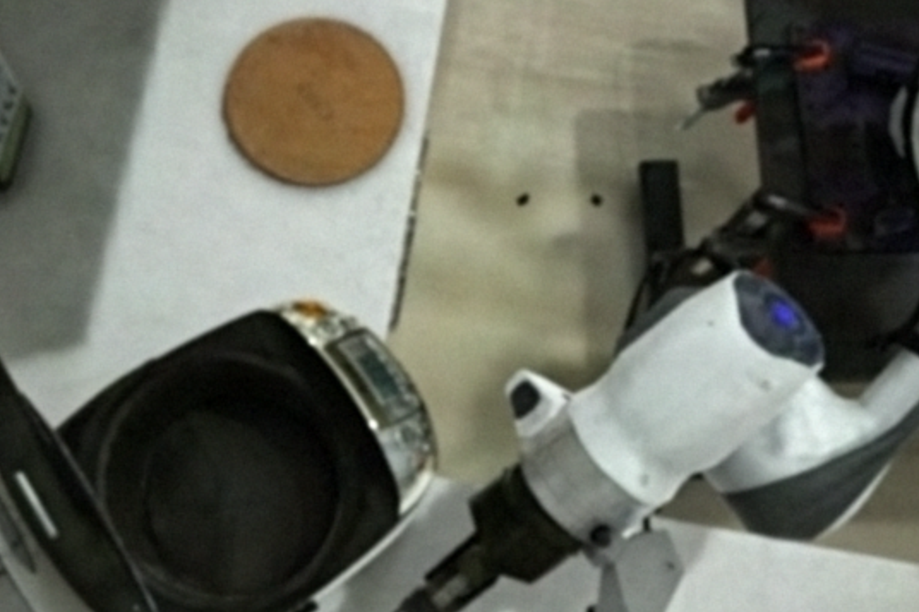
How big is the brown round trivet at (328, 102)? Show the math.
True size ≈ 18.4 cm
Endpoints: (223, 102), (404, 102)
Apparent size = 404 − 223 = 181 px
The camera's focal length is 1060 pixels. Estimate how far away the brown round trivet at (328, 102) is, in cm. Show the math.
Depth = focal length × true size ÷ apparent size = 1060 × 18.4 ÷ 181 = 107.8 cm
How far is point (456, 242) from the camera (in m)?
2.05
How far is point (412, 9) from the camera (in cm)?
110.6
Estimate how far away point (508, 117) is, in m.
2.10
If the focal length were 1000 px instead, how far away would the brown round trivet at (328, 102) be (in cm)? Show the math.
Depth = focal length × true size ÷ apparent size = 1000 × 18.4 ÷ 181 = 101.7 cm
